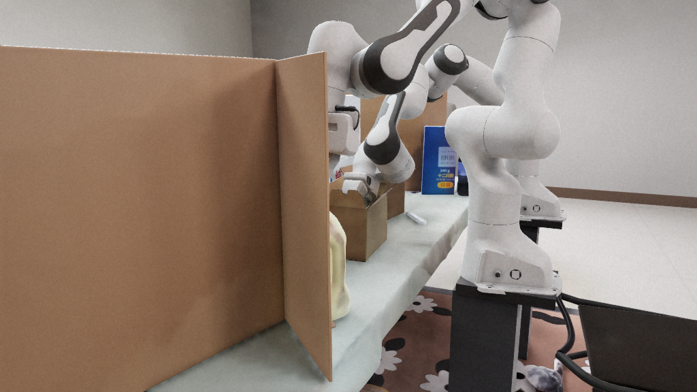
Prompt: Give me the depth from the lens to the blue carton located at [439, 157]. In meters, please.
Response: 1.957 m

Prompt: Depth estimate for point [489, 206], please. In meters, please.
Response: 0.999 m

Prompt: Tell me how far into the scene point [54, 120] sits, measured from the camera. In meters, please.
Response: 0.563 m

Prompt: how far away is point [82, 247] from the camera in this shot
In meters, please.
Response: 0.607 m

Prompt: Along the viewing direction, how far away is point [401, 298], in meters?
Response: 1.074 m

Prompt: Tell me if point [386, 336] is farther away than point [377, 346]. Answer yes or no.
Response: yes

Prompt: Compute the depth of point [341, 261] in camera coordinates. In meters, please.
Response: 0.879 m

